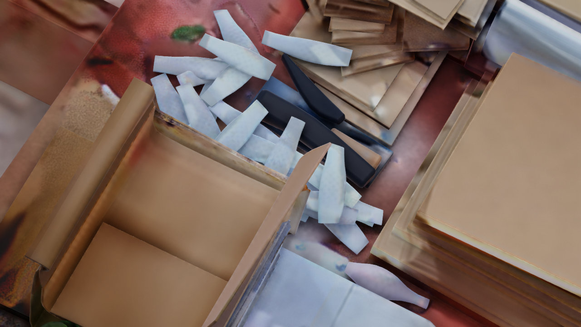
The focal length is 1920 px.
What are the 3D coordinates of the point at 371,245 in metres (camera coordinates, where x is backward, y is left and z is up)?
(-1.874, -0.079, -0.080)

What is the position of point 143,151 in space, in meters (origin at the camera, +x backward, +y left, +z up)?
(-1.792, 0.137, 0.011)

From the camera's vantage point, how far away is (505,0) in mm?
1916

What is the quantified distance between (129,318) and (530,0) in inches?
21.16

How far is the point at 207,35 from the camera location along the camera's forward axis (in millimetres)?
1911

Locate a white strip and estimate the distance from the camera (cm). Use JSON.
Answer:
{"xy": [318, 52], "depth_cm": 193.2}

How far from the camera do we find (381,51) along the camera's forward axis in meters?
1.950

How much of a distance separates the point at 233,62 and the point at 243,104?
4.9 centimetres

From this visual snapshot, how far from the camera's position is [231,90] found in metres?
1.895

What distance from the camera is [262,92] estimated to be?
1.897 m

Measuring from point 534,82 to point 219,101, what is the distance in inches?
12.18

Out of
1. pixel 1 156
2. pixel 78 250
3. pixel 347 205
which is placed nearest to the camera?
pixel 78 250

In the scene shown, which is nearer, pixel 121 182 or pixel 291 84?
pixel 121 182

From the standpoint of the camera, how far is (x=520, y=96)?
6.111 ft

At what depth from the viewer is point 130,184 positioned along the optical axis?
177.8 centimetres

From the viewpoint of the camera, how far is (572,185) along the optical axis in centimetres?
182.0

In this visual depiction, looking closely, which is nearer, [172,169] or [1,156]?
[172,169]

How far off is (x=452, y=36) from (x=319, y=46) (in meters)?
0.136
